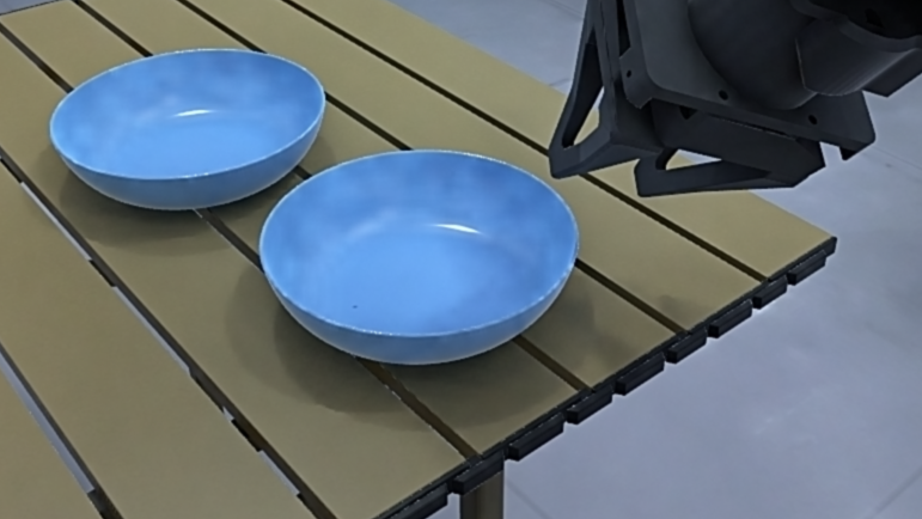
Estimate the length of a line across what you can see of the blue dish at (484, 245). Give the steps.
Actual span ≈ 13.3 cm
Edge pixels: (259, 257), (576, 257)
Apparent span = 576 - 259 = 317 px
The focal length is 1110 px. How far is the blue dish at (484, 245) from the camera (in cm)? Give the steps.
Distance = focal length · actual span / apparent span = 1110 · 13.3 / 317 = 46.6 cm
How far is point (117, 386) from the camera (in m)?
0.429
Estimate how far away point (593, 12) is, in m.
0.405
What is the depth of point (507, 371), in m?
0.439
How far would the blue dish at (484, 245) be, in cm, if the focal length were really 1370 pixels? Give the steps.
Distance = focal length · actual span / apparent span = 1370 · 13.3 / 317 = 57.5 cm
